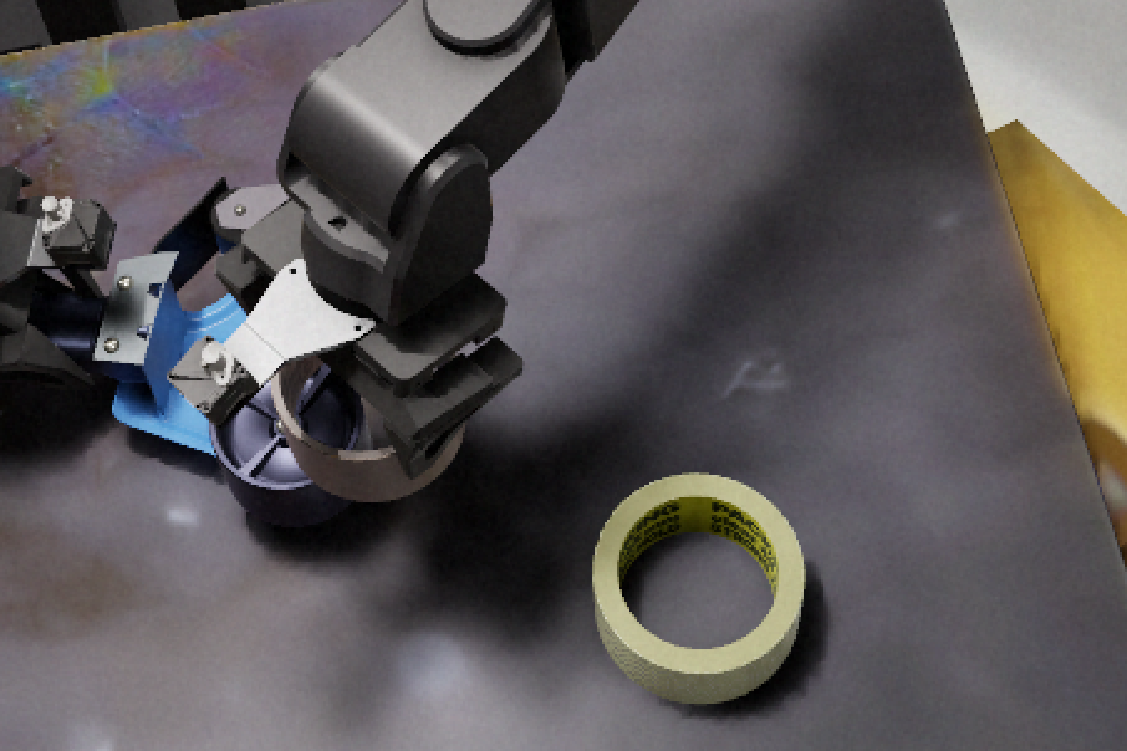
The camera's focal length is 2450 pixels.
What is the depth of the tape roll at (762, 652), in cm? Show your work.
Physical span ≈ 10.8 cm
Edge pixels: (697, 475), (697, 703)
Span in pixels = 703 − 475 = 228 px
Distance = focal length × physical span / span in pixels = 2450 × 10.8 / 228 = 116.1 cm
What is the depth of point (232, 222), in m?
1.23
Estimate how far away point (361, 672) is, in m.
1.21
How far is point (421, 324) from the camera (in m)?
1.02
